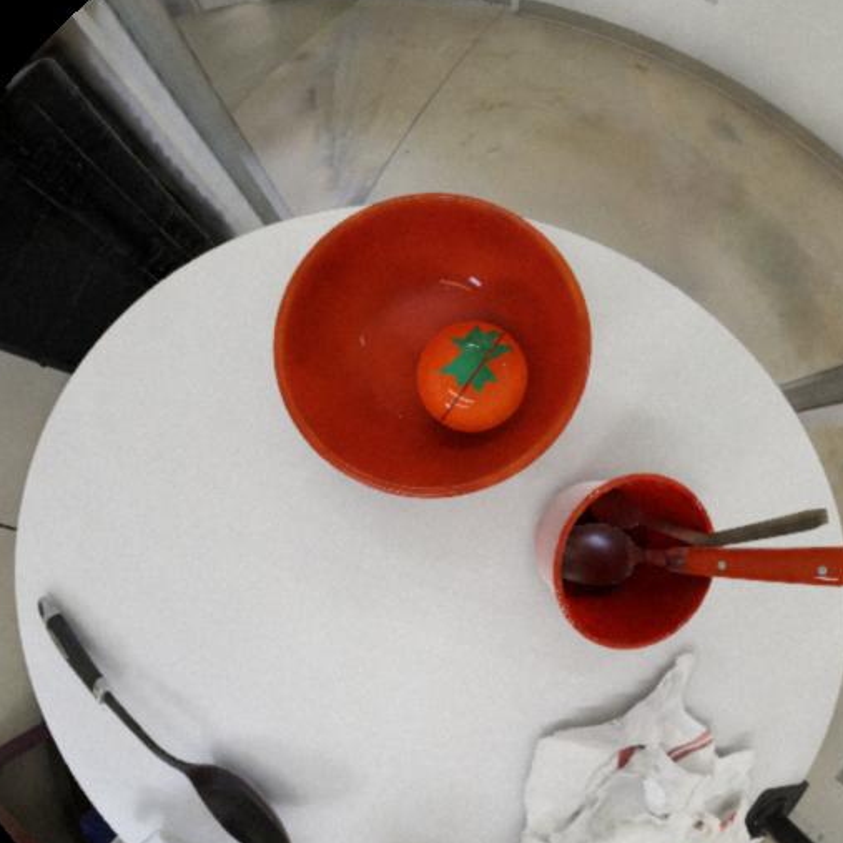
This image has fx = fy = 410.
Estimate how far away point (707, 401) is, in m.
0.270
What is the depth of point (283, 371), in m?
0.187
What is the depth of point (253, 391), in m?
0.257
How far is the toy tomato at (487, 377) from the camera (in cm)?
21.2
